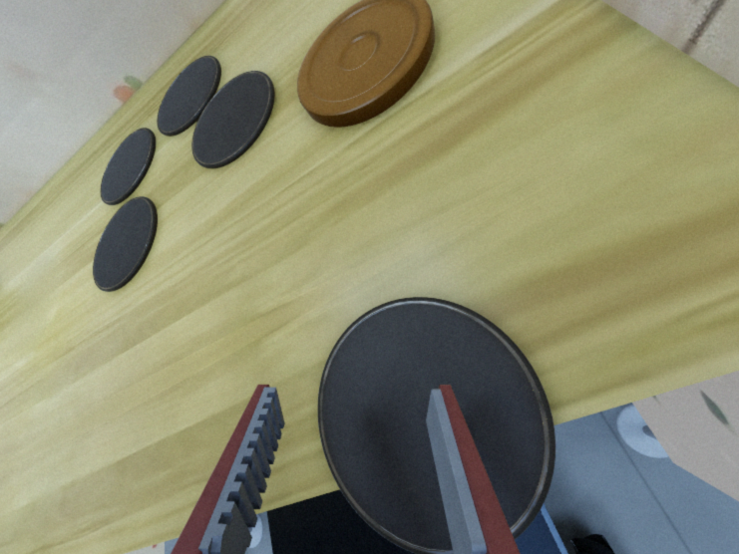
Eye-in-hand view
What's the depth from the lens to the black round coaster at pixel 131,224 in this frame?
It's about 287 mm away.
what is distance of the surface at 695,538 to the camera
Maybe 543 mm.
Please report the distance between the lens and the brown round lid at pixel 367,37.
Looks like 200 mm.
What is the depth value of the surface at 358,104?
About 182 mm.
